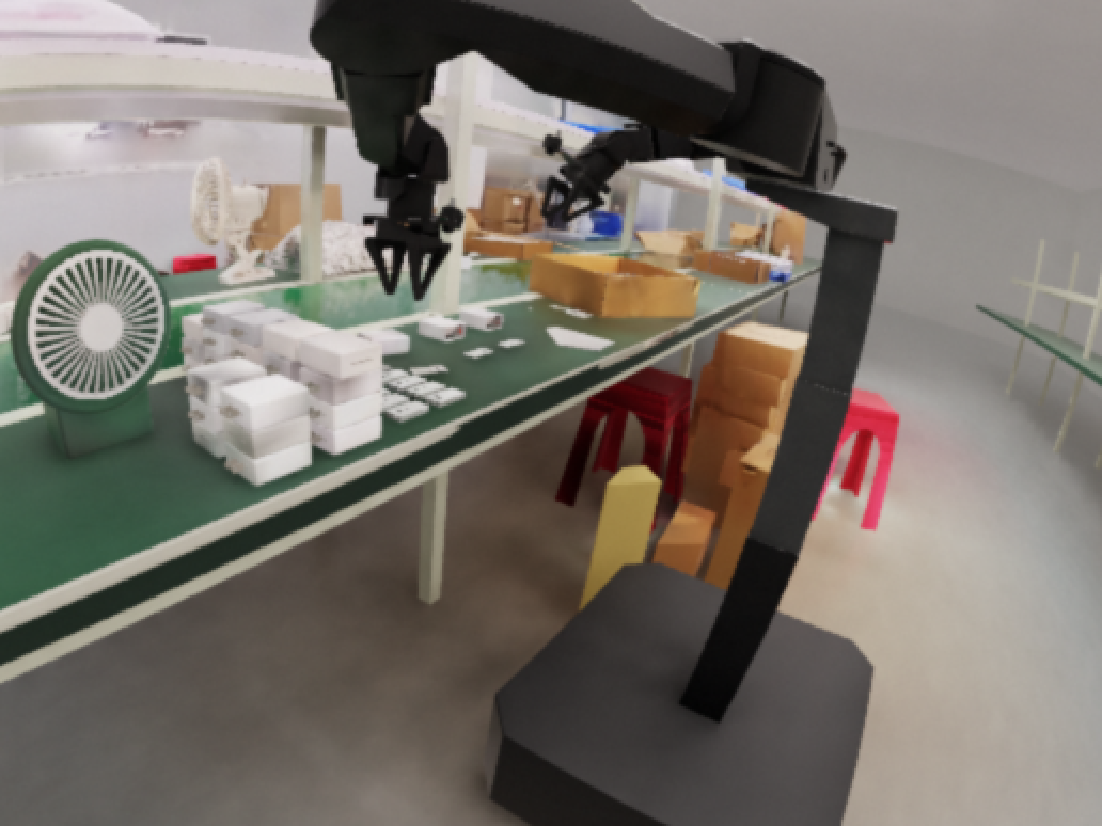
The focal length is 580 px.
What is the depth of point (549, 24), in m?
0.345
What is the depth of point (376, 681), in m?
1.152
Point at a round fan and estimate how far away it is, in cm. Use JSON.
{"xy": [82, 357], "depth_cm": 46.0}
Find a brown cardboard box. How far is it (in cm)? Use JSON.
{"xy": [660, 297], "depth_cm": 130.0}
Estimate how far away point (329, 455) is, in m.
0.547
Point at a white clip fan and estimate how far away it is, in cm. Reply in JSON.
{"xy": [250, 201], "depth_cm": 128.7}
